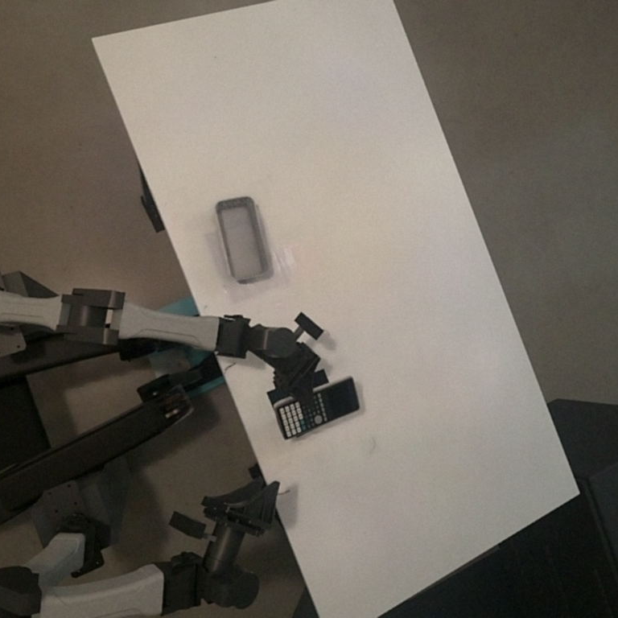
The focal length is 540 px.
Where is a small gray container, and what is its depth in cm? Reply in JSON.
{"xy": [249, 258], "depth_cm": 127.2}
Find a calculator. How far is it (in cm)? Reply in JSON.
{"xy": [305, 420], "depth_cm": 115.7}
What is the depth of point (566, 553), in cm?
176.5
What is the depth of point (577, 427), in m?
1.955
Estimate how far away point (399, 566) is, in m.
1.317
